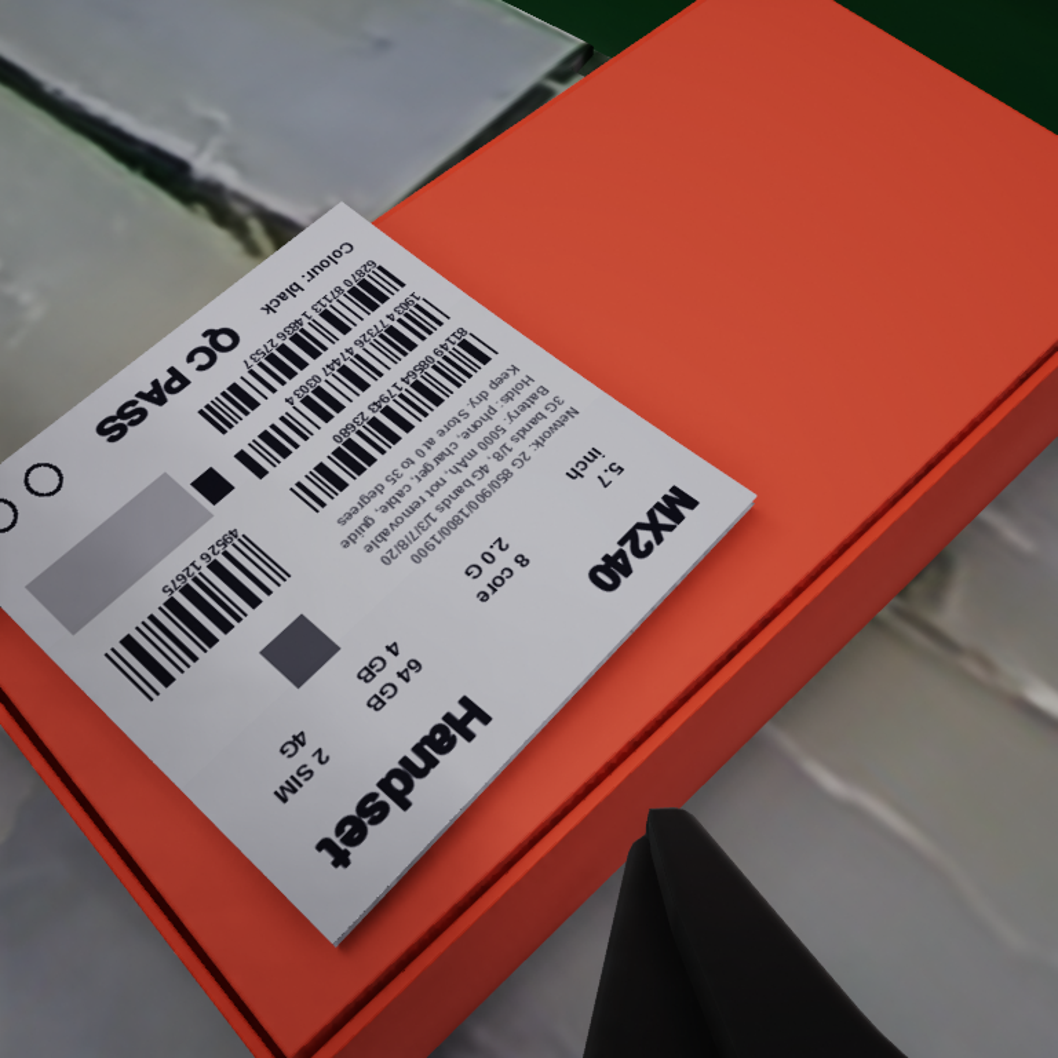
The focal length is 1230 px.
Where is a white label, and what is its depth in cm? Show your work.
Pixel: (375, 477)
Opposite edges: (132, 740), (519, 332)
Apparent size = sqrt((519 - 132)**2 + (740 - 332)**2) = 562 px
Actual size ~ 7.6 cm
Distance from the camera = focal length * actual size / apparent size = 1230 * 7.6 / 562 = 16.6 cm
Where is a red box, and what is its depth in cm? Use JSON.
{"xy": [980, 469], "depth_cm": 18.7}
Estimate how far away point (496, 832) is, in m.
0.143
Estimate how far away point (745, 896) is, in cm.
7.4
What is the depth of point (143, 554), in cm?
15.9
